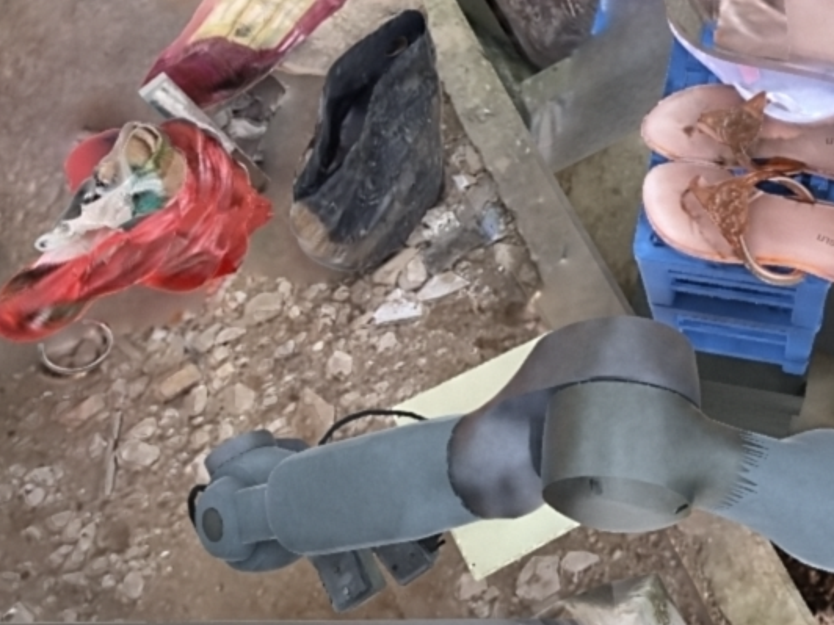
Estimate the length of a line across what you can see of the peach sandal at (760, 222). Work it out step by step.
Actual size ≈ 8.3 cm
Endpoints: (745, 266), (779, 171)
Size in the image = √((779 − 745)² + (266 − 171)²) = 101 px
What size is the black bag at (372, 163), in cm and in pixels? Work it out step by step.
Actual size ≈ 31.0 cm
Endpoints: (338, 269), (421, 12)
Size in the image = √((421 − 338)² + (269 − 12)²) = 270 px
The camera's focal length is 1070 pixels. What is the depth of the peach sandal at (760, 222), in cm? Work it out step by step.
Depth = focal length × actual size / size in the image = 1070 × 8.3 / 101 = 87.9 cm
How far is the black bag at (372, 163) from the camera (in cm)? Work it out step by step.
Depth = focal length × actual size / size in the image = 1070 × 31.0 / 270 = 122.9 cm
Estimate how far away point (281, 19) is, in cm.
113.8
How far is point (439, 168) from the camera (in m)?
1.303
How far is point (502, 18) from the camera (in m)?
1.461
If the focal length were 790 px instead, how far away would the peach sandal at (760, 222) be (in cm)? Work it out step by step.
Depth = focal length × actual size / size in the image = 790 × 8.3 / 101 = 64.9 cm
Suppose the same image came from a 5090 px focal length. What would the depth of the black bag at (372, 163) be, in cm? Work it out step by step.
Depth = focal length × actual size / size in the image = 5090 × 31.0 / 270 = 584.4 cm
